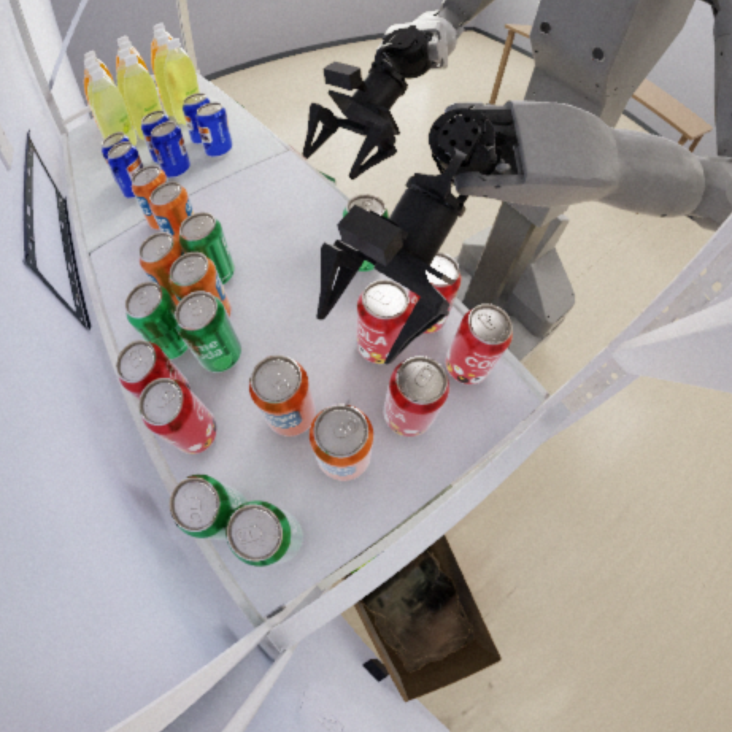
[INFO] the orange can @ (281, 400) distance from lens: 39.6 cm
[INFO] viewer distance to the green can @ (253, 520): 34.7 cm
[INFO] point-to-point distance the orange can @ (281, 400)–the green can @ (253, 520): 12.2 cm
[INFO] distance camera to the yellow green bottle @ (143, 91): 66.7 cm
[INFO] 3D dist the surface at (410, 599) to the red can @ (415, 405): 98.2 cm
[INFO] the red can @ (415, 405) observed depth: 40.6 cm
